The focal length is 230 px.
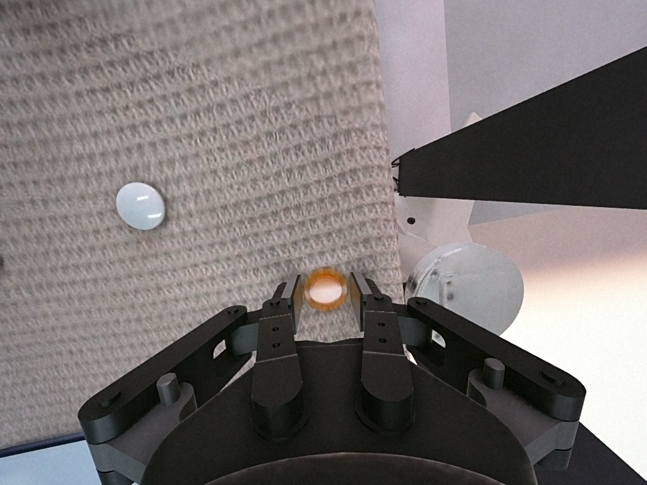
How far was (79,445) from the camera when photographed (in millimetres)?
184

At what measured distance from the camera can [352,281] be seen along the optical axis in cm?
14.5

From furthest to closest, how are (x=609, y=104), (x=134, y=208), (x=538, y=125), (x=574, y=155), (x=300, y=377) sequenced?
(x=538, y=125) → (x=574, y=155) → (x=609, y=104) → (x=134, y=208) → (x=300, y=377)

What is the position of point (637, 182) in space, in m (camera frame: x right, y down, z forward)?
(0.284, -0.055, 0.206)

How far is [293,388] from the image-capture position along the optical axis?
0.175 ft

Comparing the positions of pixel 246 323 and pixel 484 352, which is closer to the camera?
pixel 484 352

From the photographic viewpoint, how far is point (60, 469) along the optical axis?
190 millimetres

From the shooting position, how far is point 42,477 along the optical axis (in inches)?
7.54

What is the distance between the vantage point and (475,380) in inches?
2.80

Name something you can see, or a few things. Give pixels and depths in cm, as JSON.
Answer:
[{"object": "small orange disc", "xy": [321, 280], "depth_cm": 15.2}, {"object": "glossy white disc", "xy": [134, 210], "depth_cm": 13.7}]

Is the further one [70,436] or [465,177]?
[465,177]

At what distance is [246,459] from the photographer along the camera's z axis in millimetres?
47

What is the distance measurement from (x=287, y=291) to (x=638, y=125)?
0.340 metres

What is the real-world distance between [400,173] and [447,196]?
12.95 inches

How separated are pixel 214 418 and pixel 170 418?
18 mm

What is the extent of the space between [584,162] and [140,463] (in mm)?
404

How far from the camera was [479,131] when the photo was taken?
1.341ft

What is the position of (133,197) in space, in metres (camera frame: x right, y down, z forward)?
(-0.114, -0.027, 0.136)
